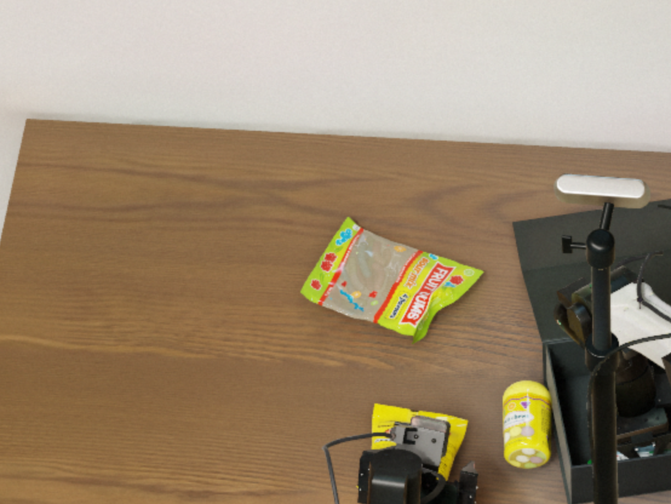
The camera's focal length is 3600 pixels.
<question>What's the camera depth reading for the green gummy bag @ 388,285? Say it as you would aloud.</question>
<answer>Four hundred thirty-eight centimetres</answer>
<question>distance camera the yellow cylindrical candy bottle @ 527,439
Say it as you would aloud.</question>
<answer>Four hundred twenty centimetres</answer>
<question>How far back from the lens is pixel 426,400? Say it as you would aloud.</question>
<answer>Four hundred thirty-one centimetres</answer>
<question>What is the depth value of pixel 638,156? Say it as you would aloud.</question>
<answer>Four hundred fifty centimetres</answer>
<question>please estimate depth for pixel 620,82
Say it as you would aloud.</question>
<answer>Four hundred fifty-one centimetres</answer>
<question>camera to pixel 323,422 distance pls
Say it as you would aloud.</question>
<answer>Four hundred thirty centimetres</answer>
